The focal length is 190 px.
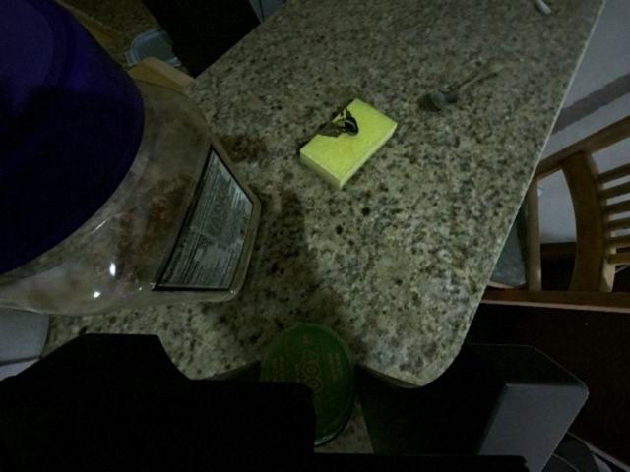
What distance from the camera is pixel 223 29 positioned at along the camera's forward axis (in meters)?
0.339

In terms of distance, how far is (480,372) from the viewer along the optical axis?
44 millimetres

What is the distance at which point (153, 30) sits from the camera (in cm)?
48.9

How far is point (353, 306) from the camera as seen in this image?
199 millimetres

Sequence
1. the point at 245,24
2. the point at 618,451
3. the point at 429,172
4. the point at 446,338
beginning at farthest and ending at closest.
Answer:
the point at 618,451 → the point at 245,24 → the point at 429,172 → the point at 446,338

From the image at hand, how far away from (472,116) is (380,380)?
359 mm

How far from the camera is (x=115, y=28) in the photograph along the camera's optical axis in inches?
20.16

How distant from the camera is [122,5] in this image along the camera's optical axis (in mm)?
541

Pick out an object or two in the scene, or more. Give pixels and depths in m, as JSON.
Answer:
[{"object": "yellow sponge", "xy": [344, 159], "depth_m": 0.228}, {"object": "small metal spoon", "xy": [438, 96], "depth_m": 0.265}, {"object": "keys", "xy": [348, 125], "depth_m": 0.236}]

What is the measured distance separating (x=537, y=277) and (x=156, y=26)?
130.3cm

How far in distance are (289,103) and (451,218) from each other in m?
0.274

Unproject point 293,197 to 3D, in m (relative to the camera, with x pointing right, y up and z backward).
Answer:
(-0.027, 0.049, -0.236)

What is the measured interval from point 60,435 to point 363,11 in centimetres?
55.9

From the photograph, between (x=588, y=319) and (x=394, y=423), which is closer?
(x=394, y=423)

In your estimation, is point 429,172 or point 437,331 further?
point 429,172

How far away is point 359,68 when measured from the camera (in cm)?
30.0

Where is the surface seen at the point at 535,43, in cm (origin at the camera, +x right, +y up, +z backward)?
(36.9, 32.1, -31.2)

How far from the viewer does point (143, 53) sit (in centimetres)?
47.8
